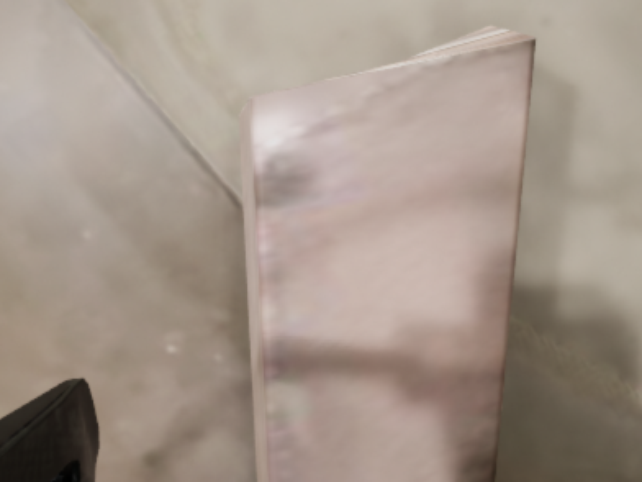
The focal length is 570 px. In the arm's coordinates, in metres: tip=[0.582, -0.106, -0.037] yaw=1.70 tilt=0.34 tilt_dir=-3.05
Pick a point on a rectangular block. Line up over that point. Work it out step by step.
Rectangular block: pixel (415, 248)
Where the gripper would land: (368, 338)
Error right in the picture ≈ 0.011 m
Error up in the picture ≈ 0.021 m
Picture right, in the arm's axes = (cos(yaw), sin(yaw)) = (cos(1.70), sin(1.70)) = (-0.129, 0.992)
Picture up, in the arm's axes = (-sin(yaw), cos(yaw)) = (-0.992, -0.129)
Move = error right × picture right + error up × picture up = 0.011 × (-0.129, 0.992) + 0.021 × (-0.992, -0.129) = (-0.022, 0.008) m
Target = tip + move = (0.582, -0.106) + (-0.022, 0.008) = (0.560, -0.098) m
Distance to move = √((-0.022)² + 0.008²) = 0.023 m
Lined up before the move (within 0.02 m)? 0.023 ≥ 0.02, so no
